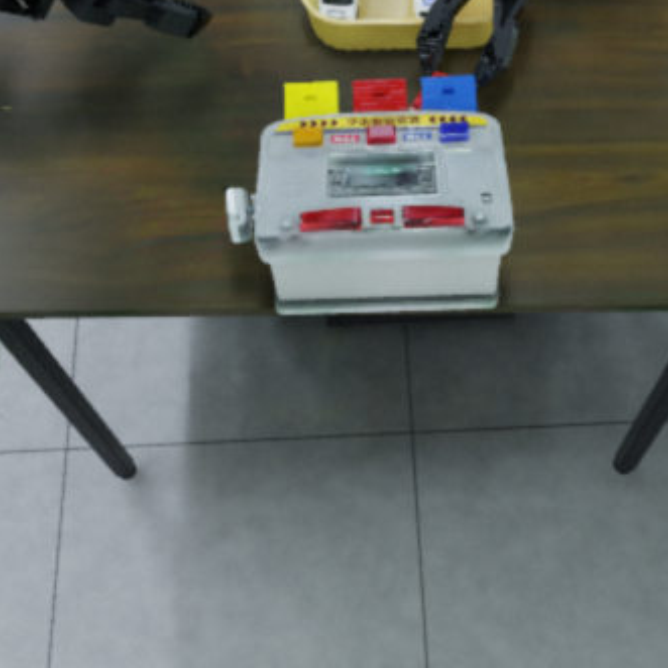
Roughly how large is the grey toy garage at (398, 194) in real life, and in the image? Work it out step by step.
Physical size ≈ 23.8 cm
Endpoints: (252, 201), (508, 190)
Size in pixels = √((508 - 252)² + (201 - 190)²) = 256 px
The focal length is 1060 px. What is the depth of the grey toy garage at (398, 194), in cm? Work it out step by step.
Distance from the camera = focal length × physical size / size in pixels = 1060 × 23.8 / 256 = 98.5 cm
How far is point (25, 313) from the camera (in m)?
1.139
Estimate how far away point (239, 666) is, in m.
1.676
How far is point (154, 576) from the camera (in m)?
1.745
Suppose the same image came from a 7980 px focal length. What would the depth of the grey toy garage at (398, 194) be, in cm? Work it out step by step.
Distance from the camera = focal length × physical size / size in pixels = 7980 × 23.8 / 256 = 741.9 cm
